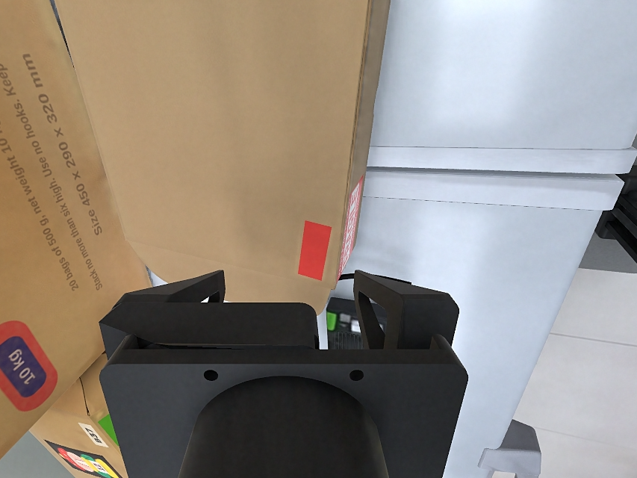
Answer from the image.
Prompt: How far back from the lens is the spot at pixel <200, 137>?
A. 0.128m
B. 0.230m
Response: B

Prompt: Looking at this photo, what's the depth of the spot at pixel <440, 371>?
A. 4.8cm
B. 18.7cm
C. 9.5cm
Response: C

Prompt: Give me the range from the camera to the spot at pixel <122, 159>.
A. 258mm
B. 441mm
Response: A

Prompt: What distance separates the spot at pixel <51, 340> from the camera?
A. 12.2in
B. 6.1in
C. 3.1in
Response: A

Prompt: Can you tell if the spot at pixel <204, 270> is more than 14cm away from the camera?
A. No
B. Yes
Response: B

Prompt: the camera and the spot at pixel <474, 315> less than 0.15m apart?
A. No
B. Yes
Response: A

